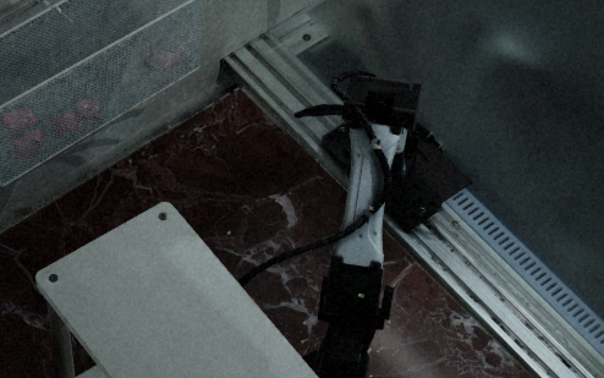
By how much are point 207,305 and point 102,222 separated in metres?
0.528

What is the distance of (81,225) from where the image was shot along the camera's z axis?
2.927 m

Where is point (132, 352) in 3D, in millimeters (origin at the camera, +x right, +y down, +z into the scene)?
(-198, 192, 2399)

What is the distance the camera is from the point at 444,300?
2.871 meters

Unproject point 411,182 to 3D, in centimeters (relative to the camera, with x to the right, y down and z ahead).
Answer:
(15.8, -0.9, 296.6)

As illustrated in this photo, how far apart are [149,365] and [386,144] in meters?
0.410

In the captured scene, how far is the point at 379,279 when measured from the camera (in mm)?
2531

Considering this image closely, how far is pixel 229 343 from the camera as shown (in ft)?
7.912

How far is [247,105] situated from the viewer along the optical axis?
3.066 m

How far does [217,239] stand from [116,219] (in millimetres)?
148

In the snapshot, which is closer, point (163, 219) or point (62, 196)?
point (163, 219)

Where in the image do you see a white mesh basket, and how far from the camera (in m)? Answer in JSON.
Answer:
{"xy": [198, 63], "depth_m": 2.844}

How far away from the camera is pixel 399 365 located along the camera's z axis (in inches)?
110.52

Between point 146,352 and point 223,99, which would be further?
point 223,99

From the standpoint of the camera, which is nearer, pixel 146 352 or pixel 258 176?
pixel 146 352

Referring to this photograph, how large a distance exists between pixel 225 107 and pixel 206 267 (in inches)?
24.71

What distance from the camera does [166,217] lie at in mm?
2515

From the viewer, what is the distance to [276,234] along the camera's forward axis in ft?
9.610
